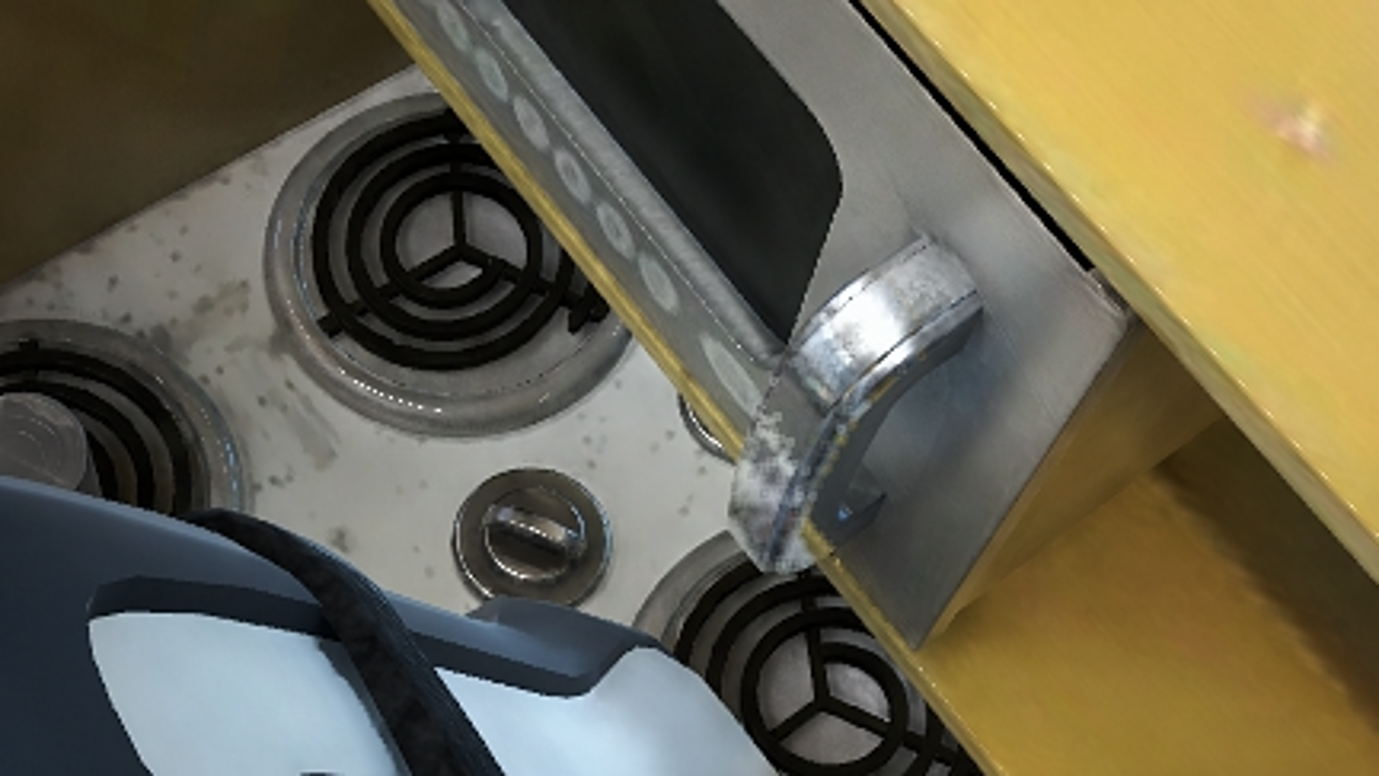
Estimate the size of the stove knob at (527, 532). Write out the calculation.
Real size ≈ 3.5 cm
Edge pixels: (496, 501), (571, 576)
Size in the image = √((571 - 496)² + (576 - 501)²) = 106 px
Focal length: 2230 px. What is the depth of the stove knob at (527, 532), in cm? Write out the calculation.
Depth = focal length · real size / size in the image = 2230 · 3.5 / 106 = 73.6 cm
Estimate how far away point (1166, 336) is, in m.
0.340
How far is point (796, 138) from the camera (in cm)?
42.9
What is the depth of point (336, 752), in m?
0.212
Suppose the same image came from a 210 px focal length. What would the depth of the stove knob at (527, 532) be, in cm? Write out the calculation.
Depth = focal length · real size / size in the image = 210 · 3.5 / 106 = 6.9 cm
